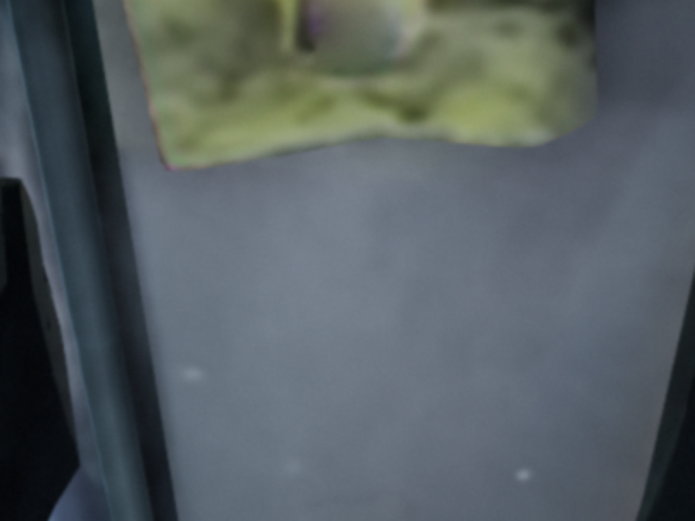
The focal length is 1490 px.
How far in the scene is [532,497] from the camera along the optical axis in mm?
200

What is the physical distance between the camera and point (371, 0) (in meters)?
0.135

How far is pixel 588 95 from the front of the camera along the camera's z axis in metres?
0.143

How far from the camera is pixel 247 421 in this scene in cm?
18.7

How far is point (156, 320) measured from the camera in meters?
0.175

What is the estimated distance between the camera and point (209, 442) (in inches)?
7.45

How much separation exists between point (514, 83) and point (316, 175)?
0.030 metres

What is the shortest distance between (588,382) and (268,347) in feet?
0.133

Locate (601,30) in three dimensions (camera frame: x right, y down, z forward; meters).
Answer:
(0.026, -0.023, 0.152)

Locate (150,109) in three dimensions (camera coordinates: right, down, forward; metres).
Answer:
(-0.018, -0.014, 0.140)

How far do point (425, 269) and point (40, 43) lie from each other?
51 millimetres

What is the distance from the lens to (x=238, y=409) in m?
0.186

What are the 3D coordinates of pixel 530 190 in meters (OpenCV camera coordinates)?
(0.020, -0.008, 0.165)

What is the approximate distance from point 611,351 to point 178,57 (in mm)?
73

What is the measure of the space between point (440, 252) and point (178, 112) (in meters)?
0.042

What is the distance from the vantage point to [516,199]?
0.166 metres

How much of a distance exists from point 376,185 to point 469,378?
0.109ft

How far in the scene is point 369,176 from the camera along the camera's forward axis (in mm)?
163
